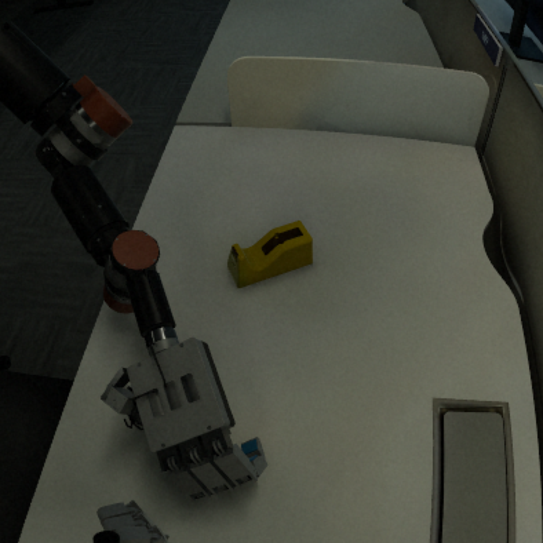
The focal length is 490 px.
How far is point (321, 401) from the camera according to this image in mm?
738

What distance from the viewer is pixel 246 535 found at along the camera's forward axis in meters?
0.605

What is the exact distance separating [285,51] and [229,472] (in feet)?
4.388

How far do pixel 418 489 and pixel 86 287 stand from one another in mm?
1518

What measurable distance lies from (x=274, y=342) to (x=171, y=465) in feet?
1.026

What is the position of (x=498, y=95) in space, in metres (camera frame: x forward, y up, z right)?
(1.041, 0.409, 0.549)

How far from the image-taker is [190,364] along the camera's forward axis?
0.563m

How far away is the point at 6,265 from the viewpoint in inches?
74.40

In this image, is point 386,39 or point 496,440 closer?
point 496,440

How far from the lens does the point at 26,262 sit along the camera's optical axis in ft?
6.229

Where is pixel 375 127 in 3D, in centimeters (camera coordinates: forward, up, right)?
(116.1, 34.9, 26.2)

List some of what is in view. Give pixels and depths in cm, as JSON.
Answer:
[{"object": "yellow tape dispenser", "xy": [292, 240], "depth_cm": 86.1}]

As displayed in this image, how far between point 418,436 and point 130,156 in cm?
206.1

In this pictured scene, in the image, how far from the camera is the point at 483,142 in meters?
1.167

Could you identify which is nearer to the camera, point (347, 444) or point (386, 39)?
point (347, 444)

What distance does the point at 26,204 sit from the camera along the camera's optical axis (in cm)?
213.8

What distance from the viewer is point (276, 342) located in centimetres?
80.6
